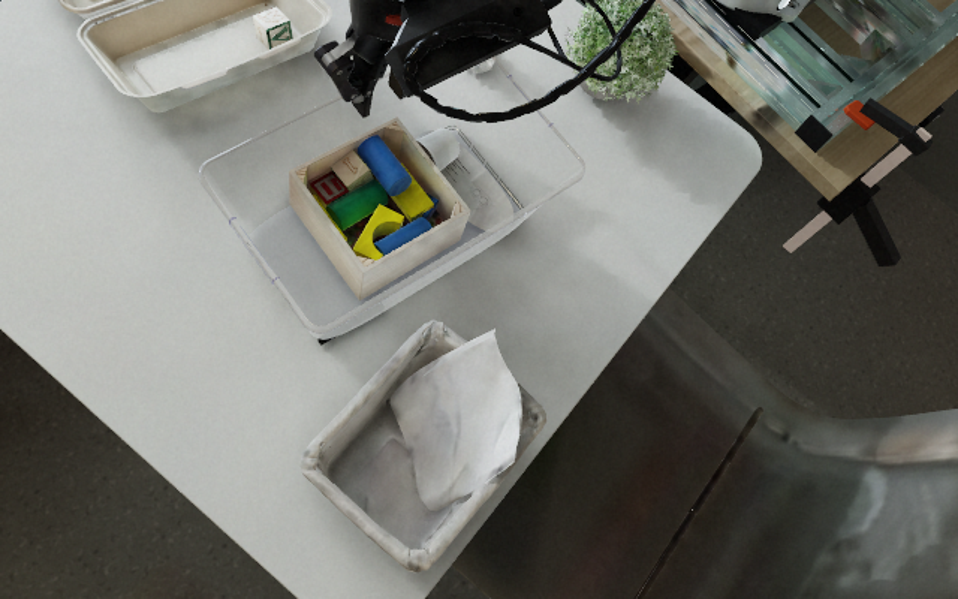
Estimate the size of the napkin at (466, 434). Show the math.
Actual span ≈ 12.0 cm
Endpoints: (435, 360), (486, 481)
Span in the image = √((486 − 435)² + (481 − 360)²) = 131 px
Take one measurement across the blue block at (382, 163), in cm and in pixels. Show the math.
Actual span ≈ 6.5 cm
Endpoints: (365, 140), (404, 191)
Span in the image = √((404 − 365)² + (191 − 140)²) = 64 px
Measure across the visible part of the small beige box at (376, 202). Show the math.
Actual span ≈ 14.5 cm
Endpoints: (336, 146), (420, 263)
Span in the image = √((420 − 336)² + (263 − 146)²) = 144 px
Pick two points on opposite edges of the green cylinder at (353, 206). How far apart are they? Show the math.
Actual span ≈ 6.3 cm
Endpoints: (332, 219), (384, 188)
Span in the image = √((384 − 332)² + (219 − 188)²) = 61 px
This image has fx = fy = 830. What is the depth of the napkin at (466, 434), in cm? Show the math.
Depth = focal length × actual span ÷ span in the image = 830 × 12.0 ÷ 131 = 76.0 cm
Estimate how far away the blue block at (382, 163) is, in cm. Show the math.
Depth = focal length × actual span ÷ span in the image = 830 × 6.5 ÷ 64 = 84.3 cm
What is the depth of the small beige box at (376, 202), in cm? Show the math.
Depth = focal length × actual span ÷ span in the image = 830 × 14.5 ÷ 144 = 83.6 cm
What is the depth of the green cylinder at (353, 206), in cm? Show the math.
Depth = focal length × actual span ÷ span in the image = 830 × 6.3 ÷ 61 = 85.7 cm
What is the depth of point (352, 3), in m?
0.657
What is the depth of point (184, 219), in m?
0.850
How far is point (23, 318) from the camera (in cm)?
77.8
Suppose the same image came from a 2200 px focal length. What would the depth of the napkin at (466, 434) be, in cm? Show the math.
Depth = focal length × actual span ÷ span in the image = 2200 × 12.0 ÷ 131 = 201.5 cm
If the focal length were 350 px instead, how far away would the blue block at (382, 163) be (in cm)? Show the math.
Depth = focal length × actual span ÷ span in the image = 350 × 6.5 ÷ 64 = 35.5 cm
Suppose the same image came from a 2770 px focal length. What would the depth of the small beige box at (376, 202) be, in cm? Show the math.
Depth = focal length × actual span ÷ span in the image = 2770 × 14.5 ÷ 144 = 278.9 cm
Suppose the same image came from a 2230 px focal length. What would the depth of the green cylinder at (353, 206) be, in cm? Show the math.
Depth = focal length × actual span ÷ span in the image = 2230 × 6.3 ÷ 61 = 230.3 cm
